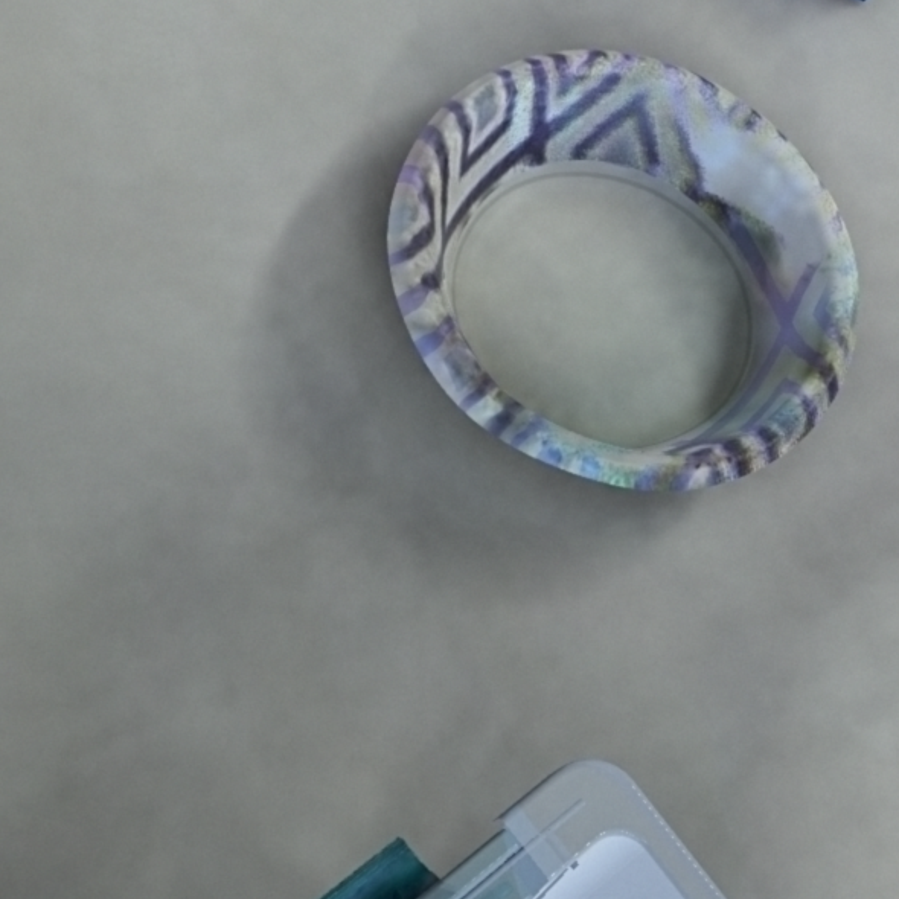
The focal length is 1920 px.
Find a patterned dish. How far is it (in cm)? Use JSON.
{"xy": [662, 249], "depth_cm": 63.2}
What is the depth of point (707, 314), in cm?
62.7
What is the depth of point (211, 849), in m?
0.508
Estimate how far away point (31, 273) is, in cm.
55.9
